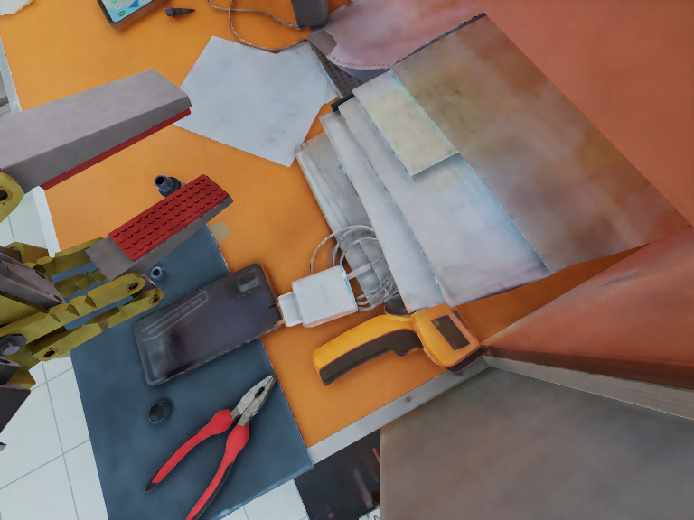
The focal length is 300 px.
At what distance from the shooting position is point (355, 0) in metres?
0.41

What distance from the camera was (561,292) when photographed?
297 millimetres

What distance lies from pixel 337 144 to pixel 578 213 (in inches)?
7.54

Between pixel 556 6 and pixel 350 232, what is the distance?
0.25 meters

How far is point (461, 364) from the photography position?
0.26 m

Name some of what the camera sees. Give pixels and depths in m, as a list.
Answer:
- white paper sheet (244,94): 0.398 m
- red handled pliers (235,441): 0.284 m
- dark grey phone (176,324): 0.325 m
- white charger (313,305): 0.293 m

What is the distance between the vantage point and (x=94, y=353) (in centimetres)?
34.1

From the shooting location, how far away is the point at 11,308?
0.362ft

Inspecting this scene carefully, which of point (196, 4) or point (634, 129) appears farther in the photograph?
point (196, 4)

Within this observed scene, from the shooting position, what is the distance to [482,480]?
16.1cm

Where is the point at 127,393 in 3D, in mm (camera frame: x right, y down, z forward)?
(-241, 146, 325)

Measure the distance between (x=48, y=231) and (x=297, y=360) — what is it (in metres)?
0.38

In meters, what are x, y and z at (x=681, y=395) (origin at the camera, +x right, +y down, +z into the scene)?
(0.114, 0.047, 0.101)

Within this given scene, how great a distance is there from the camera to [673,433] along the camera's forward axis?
12.1 centimetres

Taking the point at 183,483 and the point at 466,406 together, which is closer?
the point at 466,406

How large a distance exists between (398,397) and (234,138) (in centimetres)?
36.6

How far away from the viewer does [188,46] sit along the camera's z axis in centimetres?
43.5

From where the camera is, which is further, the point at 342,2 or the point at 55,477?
the point at 55,477
